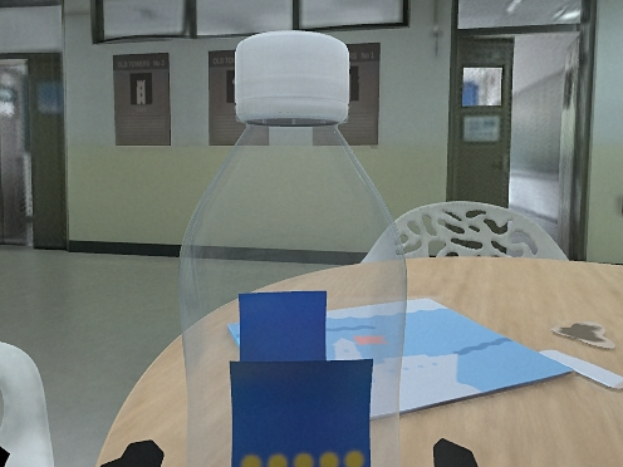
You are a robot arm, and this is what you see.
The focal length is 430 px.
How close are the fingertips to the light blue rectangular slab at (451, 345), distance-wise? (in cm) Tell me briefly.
It measures 35 centimetres.

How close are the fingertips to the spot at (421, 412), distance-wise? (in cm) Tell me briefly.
It measures 24 centimetres.

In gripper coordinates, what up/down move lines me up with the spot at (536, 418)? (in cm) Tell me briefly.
It's 8 centimetres down.

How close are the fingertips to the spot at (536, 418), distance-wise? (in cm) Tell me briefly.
It measures 28 centimetres.

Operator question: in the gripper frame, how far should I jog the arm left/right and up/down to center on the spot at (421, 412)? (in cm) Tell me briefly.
It's 9 centimetres right and 8 centimetres down.

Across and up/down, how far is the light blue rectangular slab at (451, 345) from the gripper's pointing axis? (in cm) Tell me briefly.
Move 15 centimetres right and 6 centimetres down.

